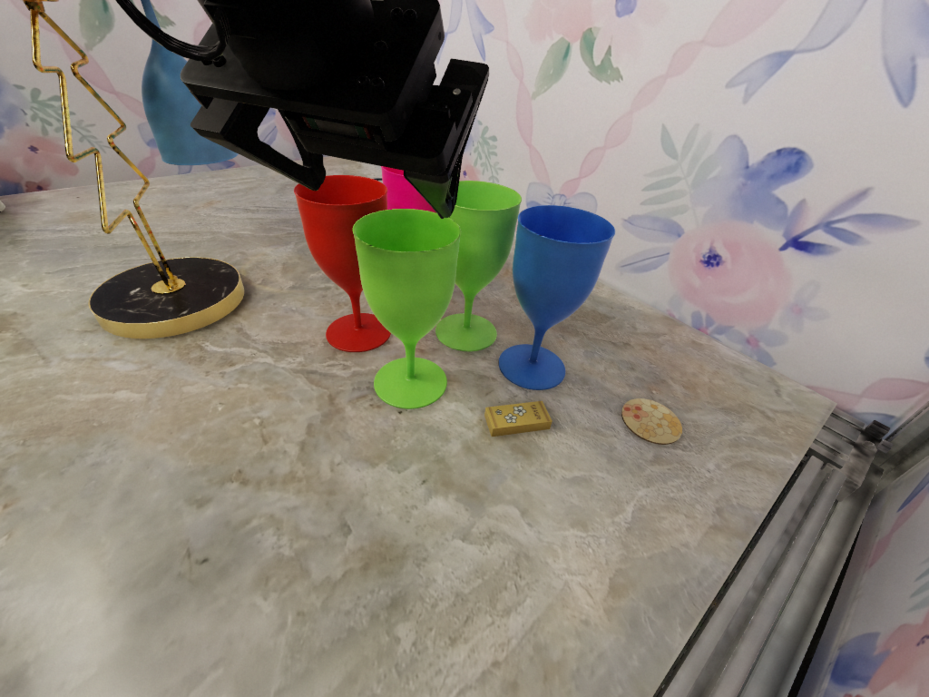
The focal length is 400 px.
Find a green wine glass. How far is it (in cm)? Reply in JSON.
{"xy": [418, 269], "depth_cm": 28.7}
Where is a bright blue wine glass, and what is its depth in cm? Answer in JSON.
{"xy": [544, 233], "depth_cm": 38.6}
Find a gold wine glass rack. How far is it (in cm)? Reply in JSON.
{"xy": [214, 290], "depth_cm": 48.1}
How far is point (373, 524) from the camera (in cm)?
29.5
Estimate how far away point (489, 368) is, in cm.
43.9
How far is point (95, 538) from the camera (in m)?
0.274
